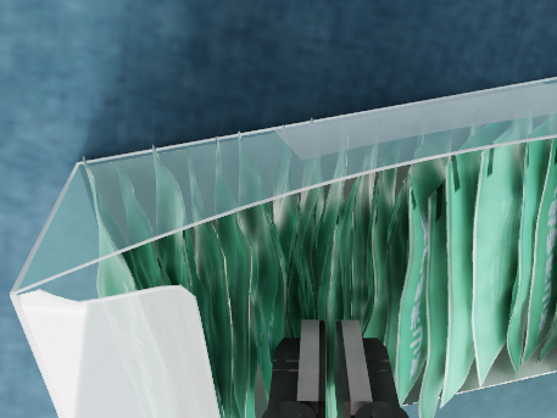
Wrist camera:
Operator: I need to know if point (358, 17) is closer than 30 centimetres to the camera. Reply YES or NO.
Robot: YES
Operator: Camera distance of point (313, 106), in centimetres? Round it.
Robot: Approximately 22 centimetres.
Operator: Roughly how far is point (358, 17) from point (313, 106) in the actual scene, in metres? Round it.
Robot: approx 0.03 metres
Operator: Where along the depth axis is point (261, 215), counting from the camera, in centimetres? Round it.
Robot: Depth: 18 centimetres.
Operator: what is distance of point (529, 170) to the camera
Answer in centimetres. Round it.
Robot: Close to 19 centimetres.
